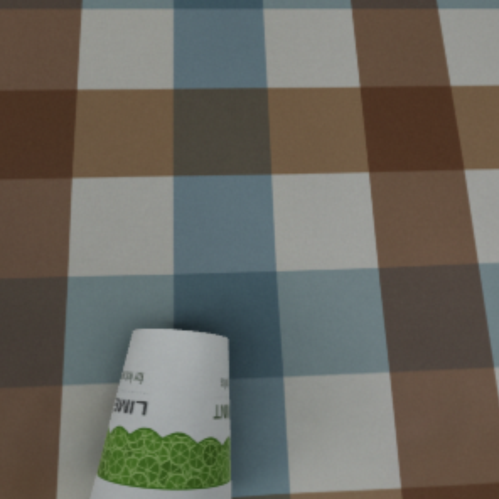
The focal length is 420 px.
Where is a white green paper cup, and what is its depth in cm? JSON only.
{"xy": [184, 479], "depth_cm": 17.7}
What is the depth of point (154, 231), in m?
0.264
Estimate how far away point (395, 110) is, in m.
0.290
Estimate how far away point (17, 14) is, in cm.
29.4
